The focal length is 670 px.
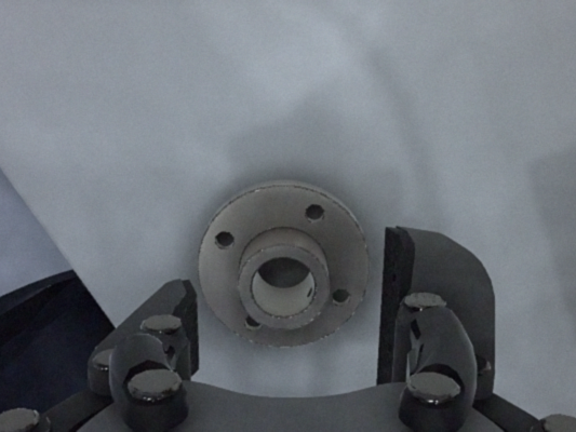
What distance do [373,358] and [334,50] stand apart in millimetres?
104

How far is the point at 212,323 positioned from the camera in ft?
0.74

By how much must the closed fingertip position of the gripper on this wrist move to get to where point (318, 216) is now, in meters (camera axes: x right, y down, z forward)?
(0.010, -0.025, 0.027)

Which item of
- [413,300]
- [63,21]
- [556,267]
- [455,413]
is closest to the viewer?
[455,413]

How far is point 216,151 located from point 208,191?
1.3cm

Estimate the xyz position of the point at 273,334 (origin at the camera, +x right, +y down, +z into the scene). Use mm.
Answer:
(-5, 39, 218)

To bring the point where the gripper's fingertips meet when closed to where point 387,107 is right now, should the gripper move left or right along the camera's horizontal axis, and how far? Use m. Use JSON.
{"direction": "right", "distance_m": 0.031}

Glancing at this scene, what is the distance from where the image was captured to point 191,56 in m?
0.20

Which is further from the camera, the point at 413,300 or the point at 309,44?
the point at 309,44

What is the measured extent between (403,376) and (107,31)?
0.13 metres

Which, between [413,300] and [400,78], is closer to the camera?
[413,300]

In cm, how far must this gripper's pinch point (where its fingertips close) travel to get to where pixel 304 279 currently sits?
3.3

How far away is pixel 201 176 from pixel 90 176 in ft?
0.12

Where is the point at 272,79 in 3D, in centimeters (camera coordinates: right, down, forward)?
(-0.5, -4.2, 20.4)

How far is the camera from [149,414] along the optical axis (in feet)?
0.32

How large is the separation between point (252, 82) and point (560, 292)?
0.403ft

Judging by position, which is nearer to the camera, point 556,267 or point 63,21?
point 63,21

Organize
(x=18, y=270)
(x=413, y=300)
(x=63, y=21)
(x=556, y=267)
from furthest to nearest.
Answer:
(x=18, y=270) > (x=556, y=267) > (x=63, y=21) > (x=413, y=300)

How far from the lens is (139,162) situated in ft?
0.69

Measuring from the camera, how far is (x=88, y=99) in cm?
20.6

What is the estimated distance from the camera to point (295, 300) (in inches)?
8.24

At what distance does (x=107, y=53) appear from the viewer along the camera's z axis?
202 mm

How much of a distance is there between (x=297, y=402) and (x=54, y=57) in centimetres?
14.2

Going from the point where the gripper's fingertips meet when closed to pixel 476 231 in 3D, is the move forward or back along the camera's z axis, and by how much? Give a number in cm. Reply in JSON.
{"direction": "forward", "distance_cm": 2.8}

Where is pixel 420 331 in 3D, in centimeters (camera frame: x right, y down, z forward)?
(2.4, 2.1, 12.2)

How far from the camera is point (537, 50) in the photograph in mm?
201

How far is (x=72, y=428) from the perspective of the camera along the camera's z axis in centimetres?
12.3
